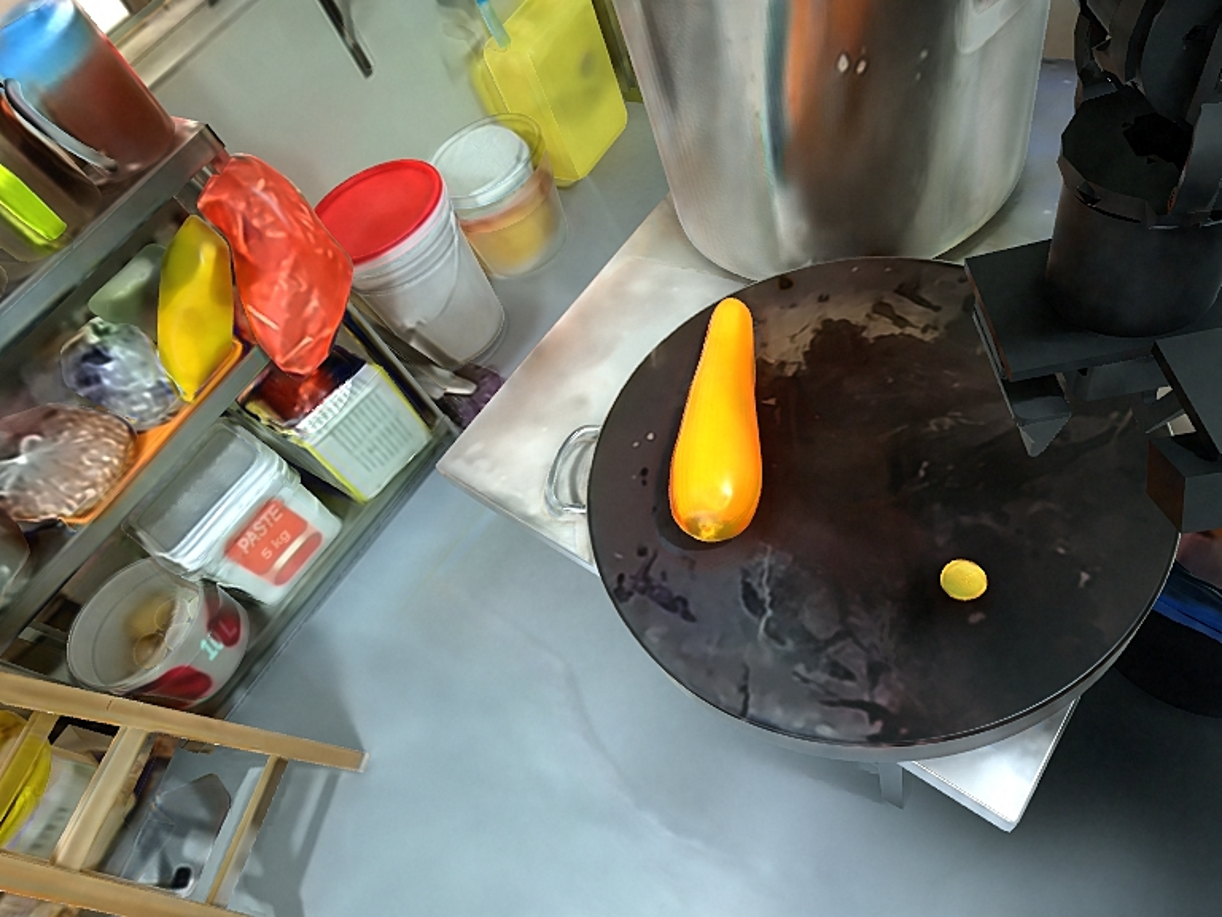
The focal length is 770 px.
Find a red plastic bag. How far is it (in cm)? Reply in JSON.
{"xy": [303, 323], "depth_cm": 116.8}
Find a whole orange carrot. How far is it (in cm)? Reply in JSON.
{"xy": [702, 499], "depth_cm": 45.9}
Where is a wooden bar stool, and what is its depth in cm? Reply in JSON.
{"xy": [58, 882], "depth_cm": 88.6}
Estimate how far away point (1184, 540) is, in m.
0.83
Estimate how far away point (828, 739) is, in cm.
41.2
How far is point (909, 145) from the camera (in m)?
0.52
